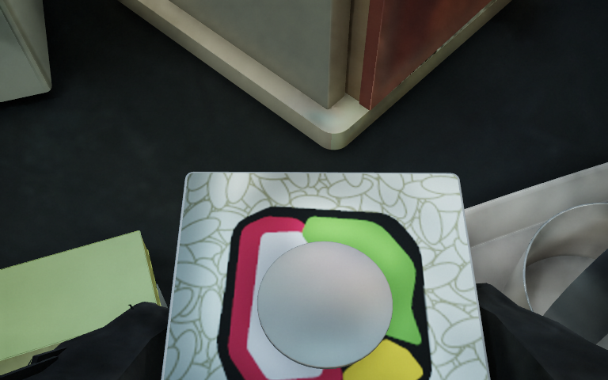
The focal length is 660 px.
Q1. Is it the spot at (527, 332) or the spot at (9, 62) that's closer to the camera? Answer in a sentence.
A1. Of the two, the spot at (527, 332) and the spot at (9, 62), the one nearest the camera is the spot at (527, 332).

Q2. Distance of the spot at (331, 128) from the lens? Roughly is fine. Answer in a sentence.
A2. The spot at (331, 128) lies at roughly 9 in from the camera.

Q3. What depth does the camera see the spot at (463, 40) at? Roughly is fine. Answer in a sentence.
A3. The distance from the camera to the spot at (463, 40) is 11 in.

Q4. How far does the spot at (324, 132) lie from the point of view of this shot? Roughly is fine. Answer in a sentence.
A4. The spot at (324, 132) is at a depth of 9 in.

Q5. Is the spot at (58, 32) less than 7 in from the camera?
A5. No.

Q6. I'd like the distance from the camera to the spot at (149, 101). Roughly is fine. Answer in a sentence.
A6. The camera is separated from the spot at (149, 101) by 10 in.

